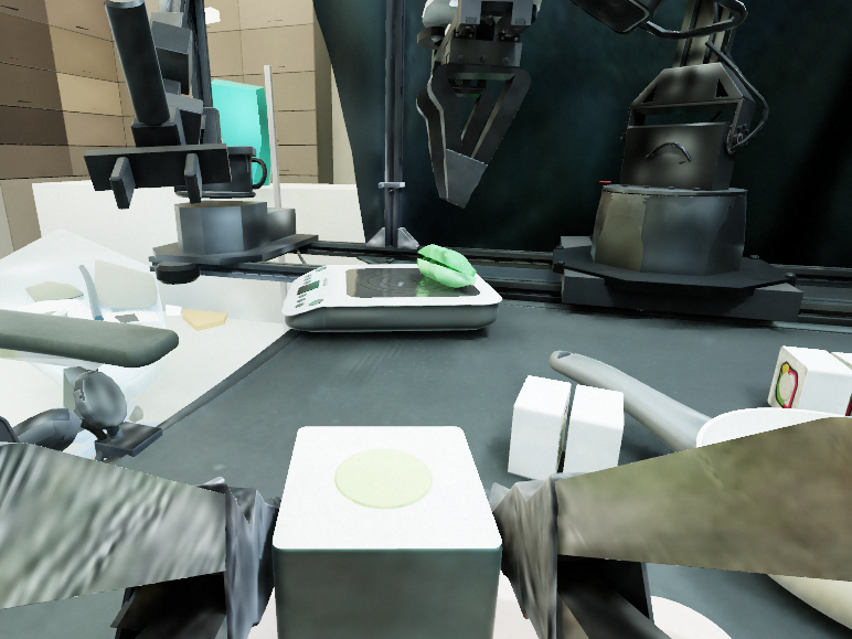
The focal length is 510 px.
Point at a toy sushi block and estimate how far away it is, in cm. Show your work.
Location: (396, 561)
Edges: (272, 538), (500, 538)
Apparent span = 500 - 272 = 228 px
True span ~ 3.6 cm
Depth = focal length * true span / apparent span = 510 * 3.6 / 228 = 8.1 cm
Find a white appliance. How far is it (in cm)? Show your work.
Location: (325, 293)
Edges: (284, 299), (500, 296)
Apparent span = sqrt((500 - 284)**2 + (299 - 296)**2) = 216 px
True span ~ 18.6 cm
Depth = focal length * true span / apparent span = 510 * 18.6 / 216 = 43.9 cm
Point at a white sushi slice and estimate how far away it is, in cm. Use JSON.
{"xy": [583, 455], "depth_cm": 22.2}
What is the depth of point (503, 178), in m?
0.689
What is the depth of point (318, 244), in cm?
77.6
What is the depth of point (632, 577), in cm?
7.2
